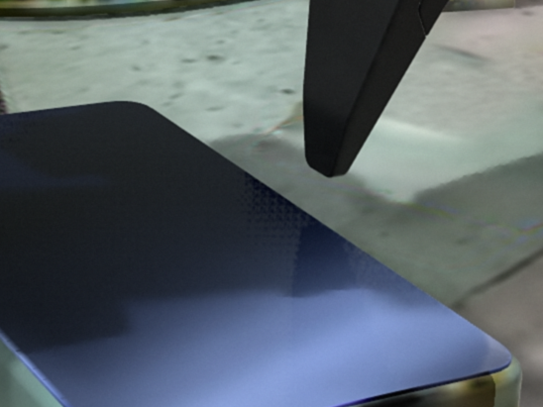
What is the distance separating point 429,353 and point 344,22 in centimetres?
8.1

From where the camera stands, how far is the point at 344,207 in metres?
0.412

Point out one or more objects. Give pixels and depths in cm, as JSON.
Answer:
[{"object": "yellow extension cord", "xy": [136, 0], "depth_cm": 52.7}]

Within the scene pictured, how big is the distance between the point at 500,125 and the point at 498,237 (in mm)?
60

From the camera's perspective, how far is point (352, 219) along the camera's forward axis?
40.6 cm

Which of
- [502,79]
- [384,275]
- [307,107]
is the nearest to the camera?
[384,275]

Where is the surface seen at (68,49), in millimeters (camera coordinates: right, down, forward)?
(-58, -44, 508)

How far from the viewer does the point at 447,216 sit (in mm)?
405

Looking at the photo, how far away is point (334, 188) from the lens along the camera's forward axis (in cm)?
42.1

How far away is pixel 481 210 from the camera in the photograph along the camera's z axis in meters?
0.407

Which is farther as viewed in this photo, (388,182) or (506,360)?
(388,182)

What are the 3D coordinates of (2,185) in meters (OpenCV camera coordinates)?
(-0.057, -0.004, 0.376)

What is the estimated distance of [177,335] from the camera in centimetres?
31.2

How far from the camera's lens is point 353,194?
0.417 metres

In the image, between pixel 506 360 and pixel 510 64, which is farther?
pixel 510 64

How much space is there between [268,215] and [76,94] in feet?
0.414

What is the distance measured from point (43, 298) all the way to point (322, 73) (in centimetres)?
8.0

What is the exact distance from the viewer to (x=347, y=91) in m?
0.359
